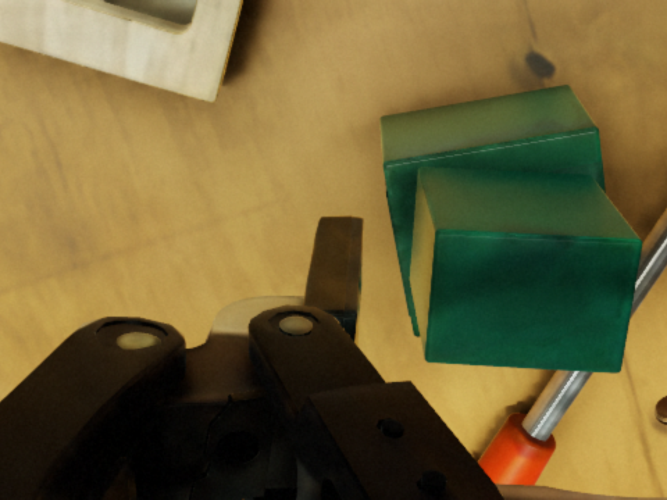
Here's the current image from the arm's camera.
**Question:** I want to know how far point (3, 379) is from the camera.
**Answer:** 242 mm

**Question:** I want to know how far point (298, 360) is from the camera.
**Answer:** 116 mm

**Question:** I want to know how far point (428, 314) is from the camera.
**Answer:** 164 mm

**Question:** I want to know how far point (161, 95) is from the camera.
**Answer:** 213 mm

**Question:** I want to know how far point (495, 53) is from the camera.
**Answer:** 207 mm

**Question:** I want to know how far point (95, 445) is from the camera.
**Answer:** 102 mm

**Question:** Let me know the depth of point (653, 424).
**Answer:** 240 mm

